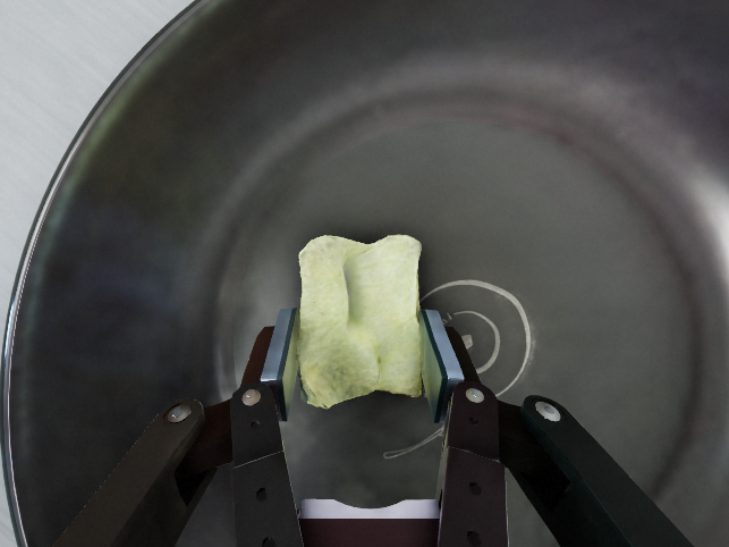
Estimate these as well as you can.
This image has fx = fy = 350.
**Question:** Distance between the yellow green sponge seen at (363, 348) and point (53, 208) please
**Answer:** Roughly 11.3cm.

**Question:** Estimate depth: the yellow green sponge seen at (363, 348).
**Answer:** Roughly 13.7cm.

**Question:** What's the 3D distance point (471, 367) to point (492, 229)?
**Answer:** Roughly 7.1cm.

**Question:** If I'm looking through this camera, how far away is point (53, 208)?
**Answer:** Roughly 10.2cm.

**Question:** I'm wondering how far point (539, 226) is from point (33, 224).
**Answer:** Roughly 19.3cm.

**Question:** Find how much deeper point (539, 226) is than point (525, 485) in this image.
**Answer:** Roughly 6.1cm.

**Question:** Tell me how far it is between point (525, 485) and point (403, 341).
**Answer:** Roughly 5.8cm.

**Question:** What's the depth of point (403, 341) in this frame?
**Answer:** Roughly 14.1cm.

